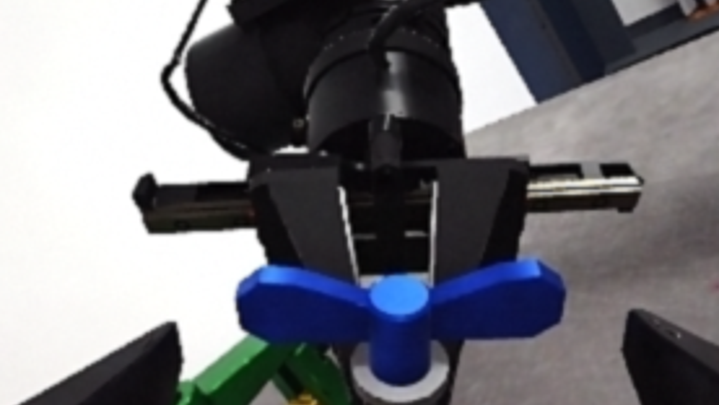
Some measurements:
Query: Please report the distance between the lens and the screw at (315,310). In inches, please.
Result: 5.8
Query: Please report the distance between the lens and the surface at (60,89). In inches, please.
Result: 28.1
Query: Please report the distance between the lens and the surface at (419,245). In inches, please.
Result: 11.6
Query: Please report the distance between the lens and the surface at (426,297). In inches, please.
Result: 5.8
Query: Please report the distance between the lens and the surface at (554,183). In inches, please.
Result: 8.8
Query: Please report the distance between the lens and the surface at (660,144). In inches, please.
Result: 24.4
